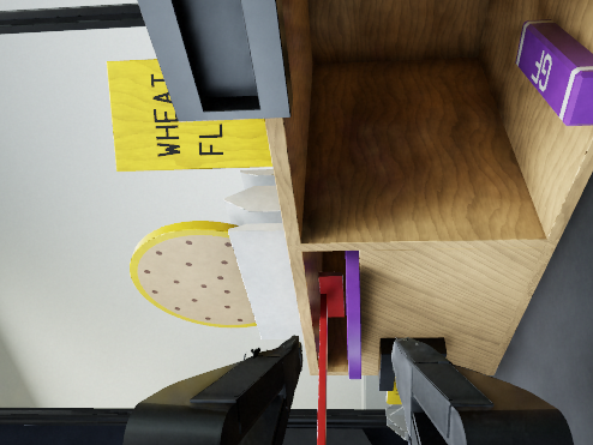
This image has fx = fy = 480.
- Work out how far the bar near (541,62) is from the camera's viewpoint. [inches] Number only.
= 7.4
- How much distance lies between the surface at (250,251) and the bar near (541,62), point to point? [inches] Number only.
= 6.7
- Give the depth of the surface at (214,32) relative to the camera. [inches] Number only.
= 5.9
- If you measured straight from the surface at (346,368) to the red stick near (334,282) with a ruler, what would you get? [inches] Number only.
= 3.3
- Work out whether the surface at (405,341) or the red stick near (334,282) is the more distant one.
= red stick near (334,282)
